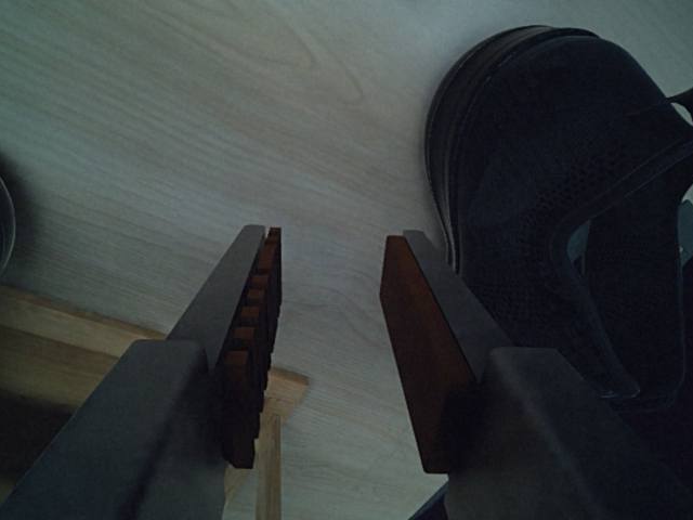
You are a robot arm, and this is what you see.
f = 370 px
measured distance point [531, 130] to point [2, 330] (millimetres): 291
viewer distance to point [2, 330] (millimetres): 208
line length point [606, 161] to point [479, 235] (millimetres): 60
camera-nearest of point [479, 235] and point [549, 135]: point [549, 135]
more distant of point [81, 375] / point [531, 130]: point [81, 375]
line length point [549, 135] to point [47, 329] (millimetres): 272
